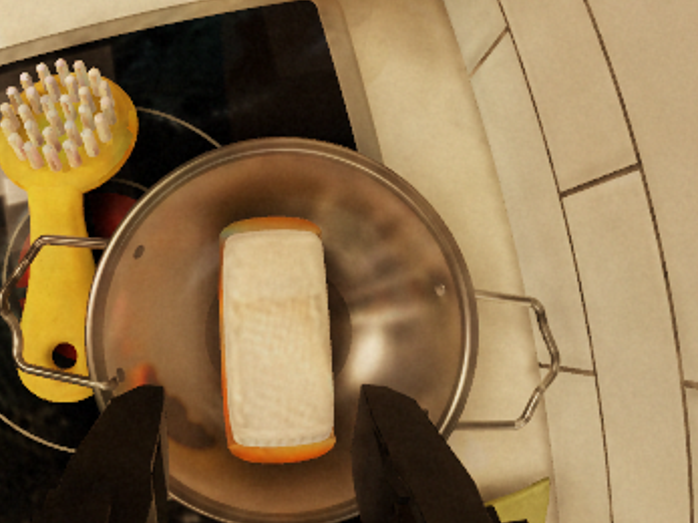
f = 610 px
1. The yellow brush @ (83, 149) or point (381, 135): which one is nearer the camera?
yellow brush @ (83, 149)
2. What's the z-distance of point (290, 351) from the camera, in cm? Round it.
14
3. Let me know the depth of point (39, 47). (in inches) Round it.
7
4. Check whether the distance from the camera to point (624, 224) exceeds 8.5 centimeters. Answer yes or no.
Yes.
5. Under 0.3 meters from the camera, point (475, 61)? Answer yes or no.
Yes.
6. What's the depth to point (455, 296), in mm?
155
